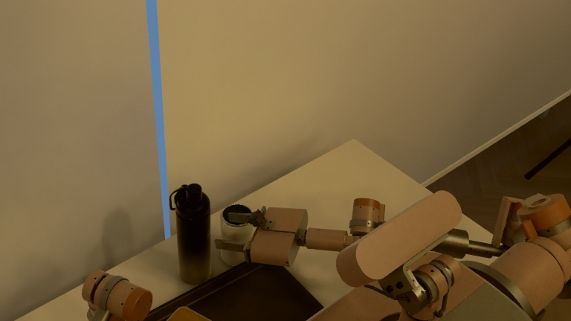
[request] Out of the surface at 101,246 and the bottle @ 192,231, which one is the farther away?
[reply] The surface at 101,246.
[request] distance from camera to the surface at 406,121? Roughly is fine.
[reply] Around 242 cm.
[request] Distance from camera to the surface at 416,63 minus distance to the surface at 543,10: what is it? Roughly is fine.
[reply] Around -44 cm.
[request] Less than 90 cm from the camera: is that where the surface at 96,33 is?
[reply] No.
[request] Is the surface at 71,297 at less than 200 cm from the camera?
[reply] Yes.
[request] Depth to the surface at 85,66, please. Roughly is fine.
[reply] Around 139 cm.
